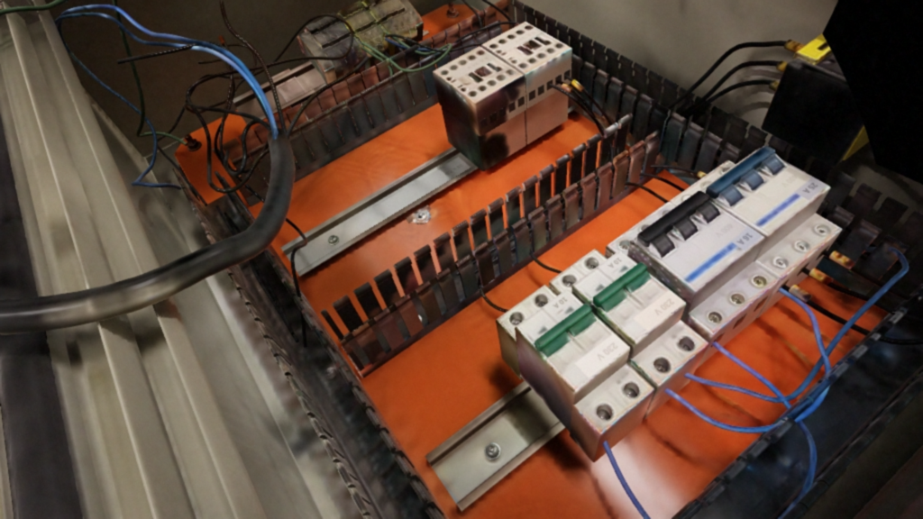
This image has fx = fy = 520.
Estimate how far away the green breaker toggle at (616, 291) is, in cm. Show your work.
Physical span ≈ 3.4 cm
Endpoints: (596, 307), (647, 269)
Apparent span = √((647 - 596)² + (307 - 269)²) = 64 px
Depth = focal length × physical span / apparent span = 520 × 3.4 / 64 = 27.6 cm
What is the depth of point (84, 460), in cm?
15.3
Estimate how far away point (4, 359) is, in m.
0.17
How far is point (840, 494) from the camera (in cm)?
27.4
